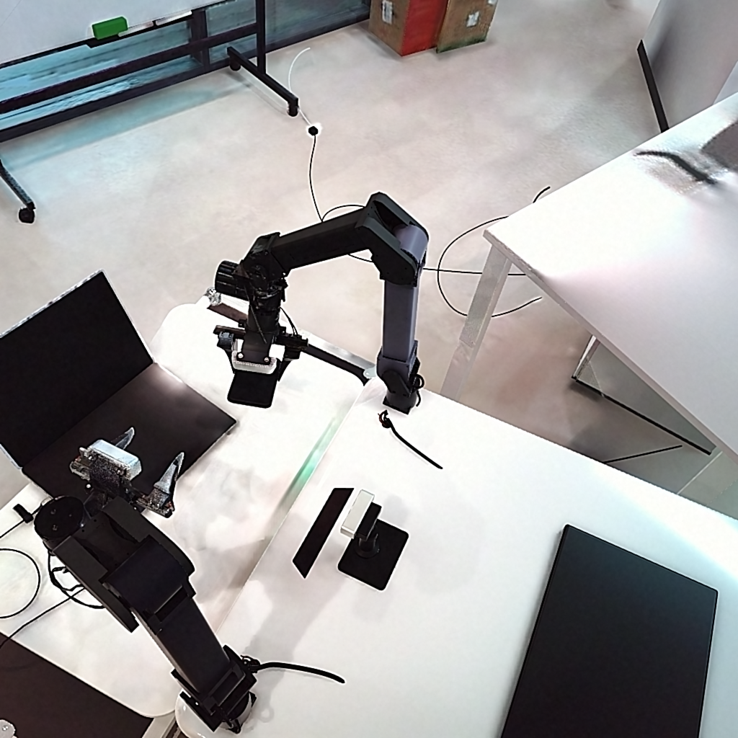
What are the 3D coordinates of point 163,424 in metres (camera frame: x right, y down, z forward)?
(-0.392, 0.105, 1.279)

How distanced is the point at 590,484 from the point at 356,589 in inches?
18.62

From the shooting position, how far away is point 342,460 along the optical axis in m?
1.211

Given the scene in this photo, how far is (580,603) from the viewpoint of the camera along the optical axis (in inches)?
41.77

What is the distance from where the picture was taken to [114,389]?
130.3 centimetres

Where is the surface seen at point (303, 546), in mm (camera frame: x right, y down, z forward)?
(-108, 293, 1105)

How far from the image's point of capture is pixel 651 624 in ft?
3.444

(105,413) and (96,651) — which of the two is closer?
(96,651)

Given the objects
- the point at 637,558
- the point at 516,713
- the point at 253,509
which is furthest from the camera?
the point at 253,509

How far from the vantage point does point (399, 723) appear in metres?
0.956

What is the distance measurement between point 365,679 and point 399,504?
29.1 cm

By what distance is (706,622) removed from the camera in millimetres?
1059

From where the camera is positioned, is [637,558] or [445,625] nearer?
[445,625]

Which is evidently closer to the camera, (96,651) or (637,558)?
(96,651)

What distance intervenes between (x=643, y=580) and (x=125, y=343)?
102.4 centimetres

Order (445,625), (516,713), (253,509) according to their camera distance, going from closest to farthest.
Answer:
(516,713), (445,625), (253,509)

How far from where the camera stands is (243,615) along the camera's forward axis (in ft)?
3.385

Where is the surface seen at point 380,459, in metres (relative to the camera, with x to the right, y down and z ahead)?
(0.020, 0.165, 1.219)

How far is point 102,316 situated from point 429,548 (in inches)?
28.80

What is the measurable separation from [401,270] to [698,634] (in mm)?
731

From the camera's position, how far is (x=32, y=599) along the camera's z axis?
1.073 meters

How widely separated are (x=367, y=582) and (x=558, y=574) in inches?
12.20

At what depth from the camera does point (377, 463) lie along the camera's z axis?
1.213 m
